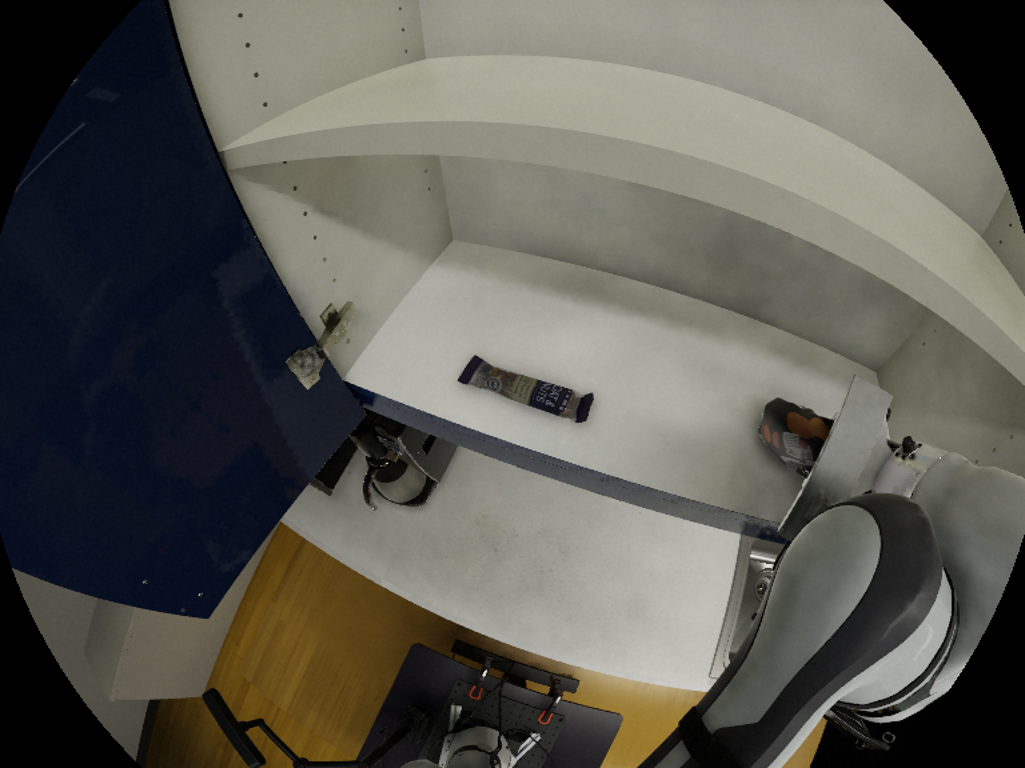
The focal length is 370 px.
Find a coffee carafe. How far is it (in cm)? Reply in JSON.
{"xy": [409, 482], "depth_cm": 93.9}
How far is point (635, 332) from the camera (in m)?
0.496
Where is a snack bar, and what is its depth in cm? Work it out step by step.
Position in the image: (477, 368)
Endpoints: (464, 369), (589, 409)
Apparent size = sqrt((589 - 464)**2 + (409 - 369)**2) = 131 px
Actual size ~ 15.9 cm
Distance = focal length * actual size / apparent size = 370 * 15.9 / 131 = 44.9 cm
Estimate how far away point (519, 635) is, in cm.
79.6
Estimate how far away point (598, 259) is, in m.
0.556
